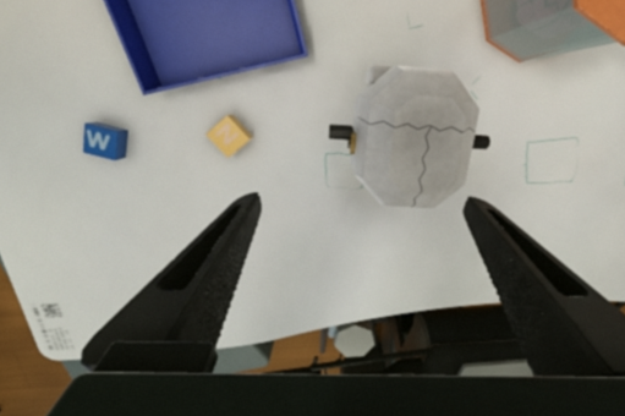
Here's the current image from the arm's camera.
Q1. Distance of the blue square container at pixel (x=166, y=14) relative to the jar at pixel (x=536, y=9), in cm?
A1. 30.1

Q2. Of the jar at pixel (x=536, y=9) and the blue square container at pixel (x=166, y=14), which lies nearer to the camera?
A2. jar

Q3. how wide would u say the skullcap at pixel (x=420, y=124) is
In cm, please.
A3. 7.9

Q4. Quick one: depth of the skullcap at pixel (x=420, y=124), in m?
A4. 0.167

